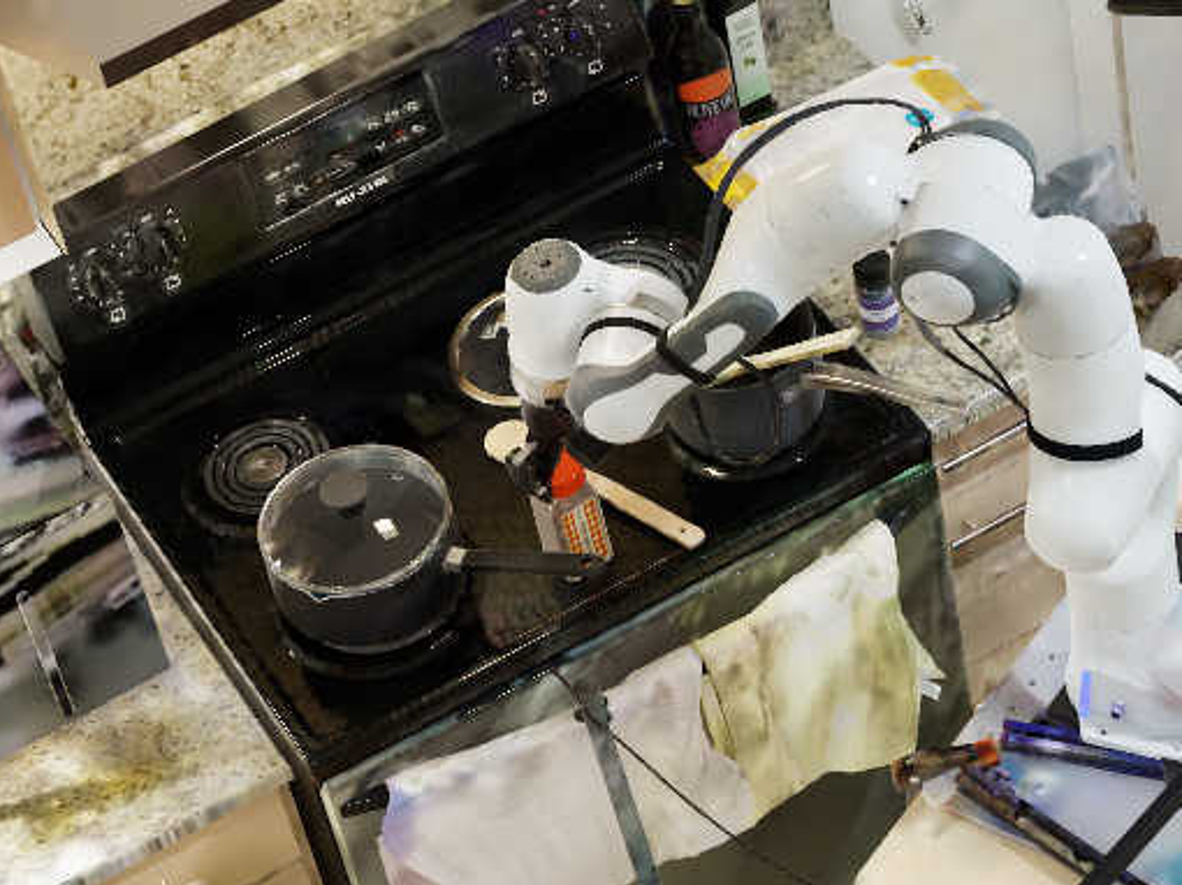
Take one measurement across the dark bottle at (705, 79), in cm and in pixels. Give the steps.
Physical size ≈ 7.2 cm
Endpoints: (670, 86), (732, 74)
Size in pixels = √((732 - 670)² + (86 - 74)²) = 63 px
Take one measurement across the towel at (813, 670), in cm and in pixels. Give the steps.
Physical size ≈ 24.7 cm
Endpoints: (707, 717), (910, 629)
Size in pixels = √((910 - 707)² + (717 - 629)²) = 221 px
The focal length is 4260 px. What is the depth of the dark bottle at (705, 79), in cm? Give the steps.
Depth = focal length × physical size / size in pixels = 4260 × 7.2 / 63 = 486.9 cm
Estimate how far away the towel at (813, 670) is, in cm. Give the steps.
Depth = focal length × physical size / size in pixels = 4260 × 24.7 / 221 = 476.1 cm
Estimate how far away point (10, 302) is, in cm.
471.4
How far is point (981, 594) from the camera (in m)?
4.909
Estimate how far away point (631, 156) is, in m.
4.897
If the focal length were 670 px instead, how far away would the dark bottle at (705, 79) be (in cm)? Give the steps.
Depth = focal length × physical size / size in pixels = 670 × 7.2 / 63 = 76.6 cm
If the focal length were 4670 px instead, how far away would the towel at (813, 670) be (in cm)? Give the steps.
Depth = focal length × physical size / size in pixels = 4670 × 24.7 / 221 = 521.9 cm
